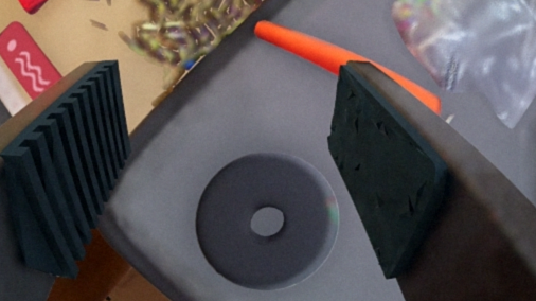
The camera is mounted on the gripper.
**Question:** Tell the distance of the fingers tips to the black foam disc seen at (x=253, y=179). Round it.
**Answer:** 3 inches

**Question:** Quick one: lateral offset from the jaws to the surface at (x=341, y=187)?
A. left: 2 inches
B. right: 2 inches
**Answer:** B.

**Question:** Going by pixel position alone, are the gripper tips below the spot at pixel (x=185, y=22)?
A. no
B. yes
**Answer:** B.

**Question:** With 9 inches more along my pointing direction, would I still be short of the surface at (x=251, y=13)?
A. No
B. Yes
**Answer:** A.

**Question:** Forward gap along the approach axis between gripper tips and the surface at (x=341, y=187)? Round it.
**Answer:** 2 inches

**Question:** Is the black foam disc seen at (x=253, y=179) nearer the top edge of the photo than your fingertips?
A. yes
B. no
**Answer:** B.

